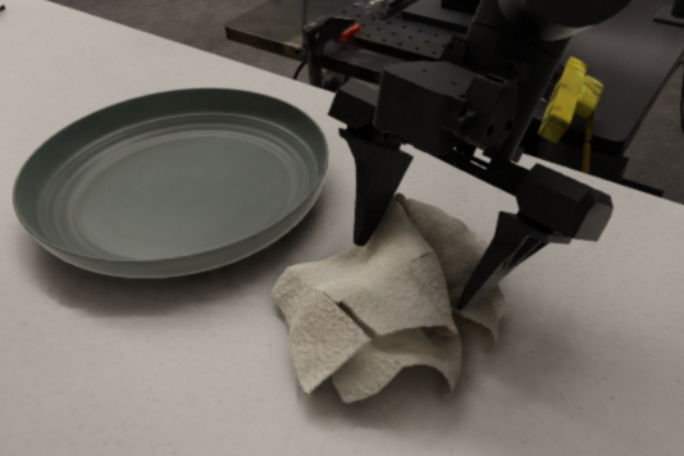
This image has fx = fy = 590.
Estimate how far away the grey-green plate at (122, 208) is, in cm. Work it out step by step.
Actual size ≈ 25.1 cm
Edge pixels: (14, 209), (329, 157)
Apparent size = sqrt((329 - 14)^2 + (209 - 157)^2) = 319 px
Depth = focal length * actual size / apparent size = 590 * 25.1 / 319 = 46.4 cm
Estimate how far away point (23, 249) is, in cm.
46.6
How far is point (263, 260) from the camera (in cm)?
45.5
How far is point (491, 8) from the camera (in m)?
0.331
